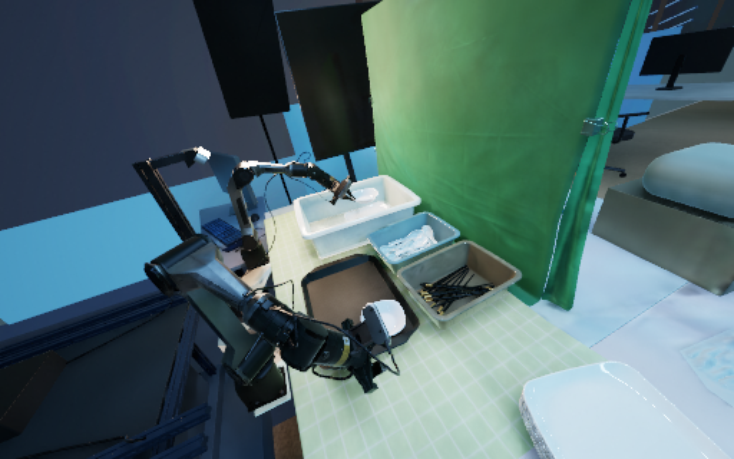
From where the picture was taken, the blue bin located at (417, 223) is about 42.4 in away.
The distance from the camera to pixel (367, 114) is 60.0 in.
The camera's distance to the brown bin located at (479, 257) comes out to 33.0 in.
